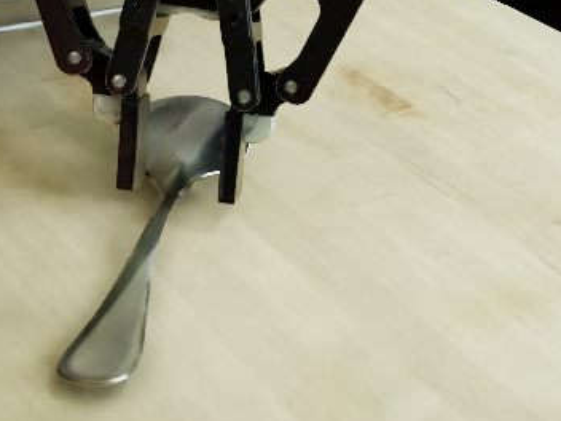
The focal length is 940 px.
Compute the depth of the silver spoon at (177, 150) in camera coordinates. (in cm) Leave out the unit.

41.4

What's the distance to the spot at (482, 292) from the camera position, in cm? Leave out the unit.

36.6

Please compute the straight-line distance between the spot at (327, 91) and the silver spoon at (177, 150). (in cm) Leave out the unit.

11.9

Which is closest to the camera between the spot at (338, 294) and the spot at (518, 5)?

spot at (338, 294)

